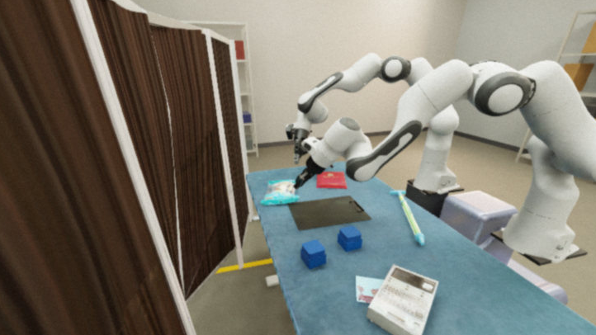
Operator: Quick one: depth of the red certificate folder at x=332, y=182?
Robot: 1360 millimeters
Operator: Tell me how far it is between the toy hand pump at x=409, y=217 and the red certificate folder at x=332, y=182.
Robot: 461 millimeters
Operator: Which is closer: the surface at x=131, y=244, the black clipboard at x=354, y=211?
Robot: the surface at x=131, y=244
Operator: Tell me the distance from the viewpoint to the white cardboard box at x=408, y=297.
Robot: 608 millimeters
Operator: When you look at this picture and think about how far things are from the camera, which would you say is nearer, the toy hand pump at x=409, y=217 or the surface at x=233, y=200?
Robot: the toy hand pump at x=409, y=217
